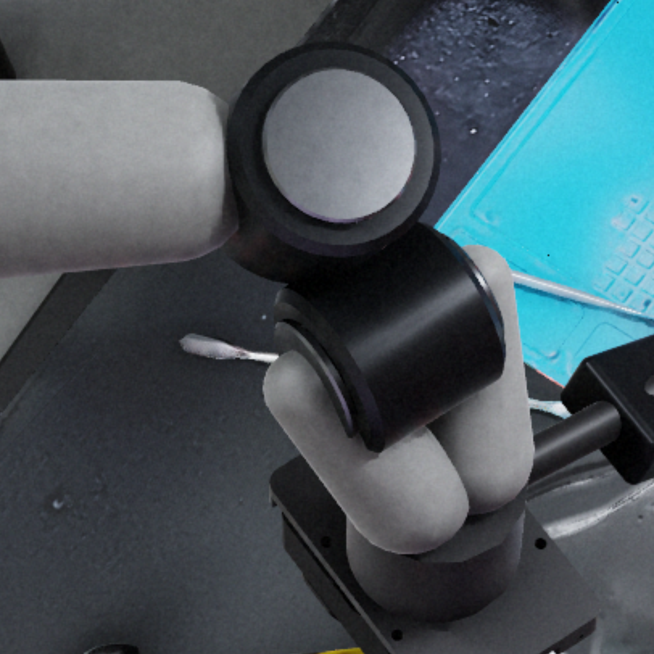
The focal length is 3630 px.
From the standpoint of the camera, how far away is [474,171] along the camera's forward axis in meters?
1.385

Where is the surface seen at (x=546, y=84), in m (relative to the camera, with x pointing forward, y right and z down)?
(1.393, 0.084, -0.093)

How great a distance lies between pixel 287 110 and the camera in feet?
3.434

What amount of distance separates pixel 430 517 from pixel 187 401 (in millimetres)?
268

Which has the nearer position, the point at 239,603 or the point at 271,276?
the point at 271,276

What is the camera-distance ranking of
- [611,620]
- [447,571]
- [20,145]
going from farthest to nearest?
1. [611,620]
2. [447,571]
3. [20,145]

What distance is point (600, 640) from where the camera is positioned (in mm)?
1304

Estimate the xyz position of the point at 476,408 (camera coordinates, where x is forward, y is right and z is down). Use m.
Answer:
(1.110, 0.046, 0.025)

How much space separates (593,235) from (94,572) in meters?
0.226

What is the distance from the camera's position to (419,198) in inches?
41.59

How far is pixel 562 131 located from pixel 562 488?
0.477 feet

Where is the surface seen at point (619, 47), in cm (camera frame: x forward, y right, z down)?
(139.6, 11.2, -10.8)

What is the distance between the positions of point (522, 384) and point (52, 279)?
912mm

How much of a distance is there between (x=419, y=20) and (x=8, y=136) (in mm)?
410

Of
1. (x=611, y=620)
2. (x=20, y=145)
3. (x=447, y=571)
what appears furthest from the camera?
(x=611, y=620)

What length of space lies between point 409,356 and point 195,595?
0.926 feet

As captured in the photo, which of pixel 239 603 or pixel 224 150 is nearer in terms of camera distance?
pixel 224 150

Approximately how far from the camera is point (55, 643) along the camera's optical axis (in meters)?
1.333

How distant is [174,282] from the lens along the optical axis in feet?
4.542

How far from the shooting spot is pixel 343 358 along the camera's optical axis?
1.071m

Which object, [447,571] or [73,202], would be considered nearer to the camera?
[73,202]

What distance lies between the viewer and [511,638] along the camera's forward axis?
116.2 cm

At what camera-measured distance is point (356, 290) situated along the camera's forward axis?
1.078 m
